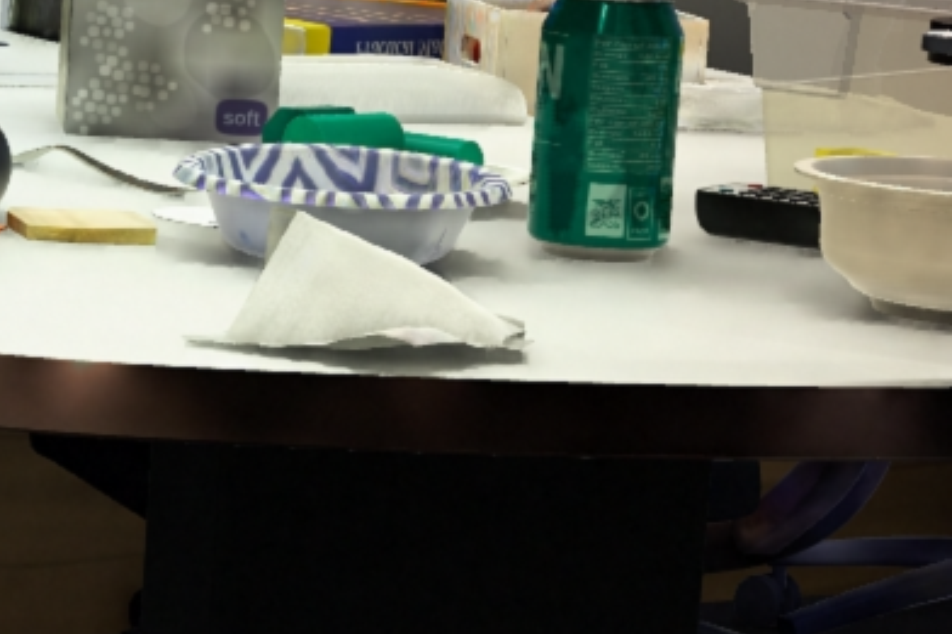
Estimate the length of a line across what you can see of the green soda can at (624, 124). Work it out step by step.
True size ≈ 6.5 cm
Endpoints: (534, 118), (677, 129)
Size in pixels = √((677 - 534)² + (129 - 118)²) = 143 px
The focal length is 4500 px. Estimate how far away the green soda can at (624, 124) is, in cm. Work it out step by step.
Distance = focal length × true size / size in pixels = 4500 × 6.5 / 143 = 204.5 cm
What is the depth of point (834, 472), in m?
3.372
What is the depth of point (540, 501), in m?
2.345
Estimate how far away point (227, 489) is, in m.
2.254
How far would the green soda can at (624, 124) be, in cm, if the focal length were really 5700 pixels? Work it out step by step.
Distance = focal length × true size / size in pixels = 5700 × 6.5 / 143 = 259.1 cm
